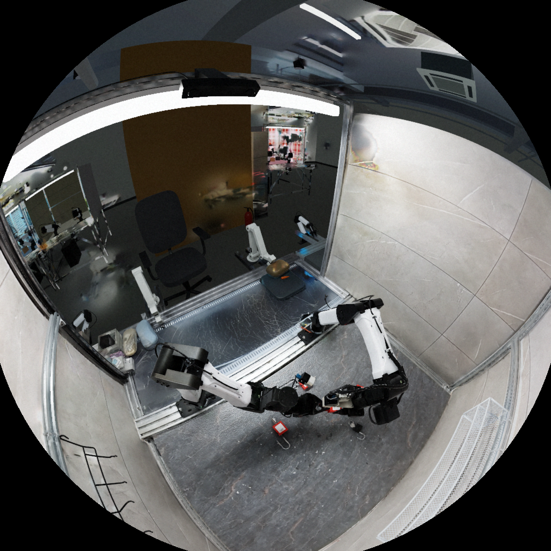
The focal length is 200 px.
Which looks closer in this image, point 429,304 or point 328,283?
point 429,304

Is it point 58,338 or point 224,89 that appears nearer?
point 224,89

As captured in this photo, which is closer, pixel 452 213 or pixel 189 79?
pixel 189 79

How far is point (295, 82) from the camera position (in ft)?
1.336

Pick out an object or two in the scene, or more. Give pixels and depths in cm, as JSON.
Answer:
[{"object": "beige case", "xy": [132, 338], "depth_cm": 76.2}, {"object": "pale blue case", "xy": [150, 339], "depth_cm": 77.3}, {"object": "dark rounded square slab", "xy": [284, 289], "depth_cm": 106.9}]

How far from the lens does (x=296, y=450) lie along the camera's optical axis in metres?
0.504

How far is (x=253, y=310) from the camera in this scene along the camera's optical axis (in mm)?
987

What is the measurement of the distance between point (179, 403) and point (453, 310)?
1.160 metres

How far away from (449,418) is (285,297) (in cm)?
102.3

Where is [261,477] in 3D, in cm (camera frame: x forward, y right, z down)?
(42.3, -4.8, 68.1)

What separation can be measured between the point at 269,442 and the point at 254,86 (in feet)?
3.307

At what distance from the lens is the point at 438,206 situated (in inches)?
20.26

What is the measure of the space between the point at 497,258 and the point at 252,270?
124.3 centimetres

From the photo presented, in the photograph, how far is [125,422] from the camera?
444 millimetres

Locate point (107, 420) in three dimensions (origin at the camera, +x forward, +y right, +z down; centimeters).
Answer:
(35.3, -54.4, 46.9)

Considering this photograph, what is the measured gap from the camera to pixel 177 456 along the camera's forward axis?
0.446m

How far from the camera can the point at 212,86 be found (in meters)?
0.237

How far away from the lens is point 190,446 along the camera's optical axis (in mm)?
485
